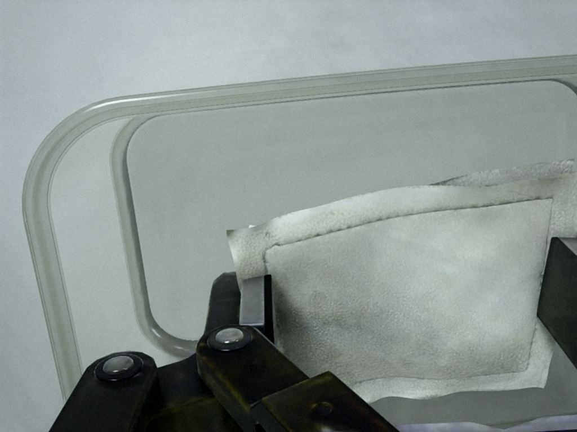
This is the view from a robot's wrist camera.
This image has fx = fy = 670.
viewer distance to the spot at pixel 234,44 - 202 mm
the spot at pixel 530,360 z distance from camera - 171 mm
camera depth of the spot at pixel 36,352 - 231 mm
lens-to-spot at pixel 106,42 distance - 199 mm
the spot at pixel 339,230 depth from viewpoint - 142 mm
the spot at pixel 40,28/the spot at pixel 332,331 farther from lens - the spot at pixel 40,28
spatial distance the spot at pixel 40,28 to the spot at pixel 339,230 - 115 mm
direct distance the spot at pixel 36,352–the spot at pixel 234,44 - 124 mm
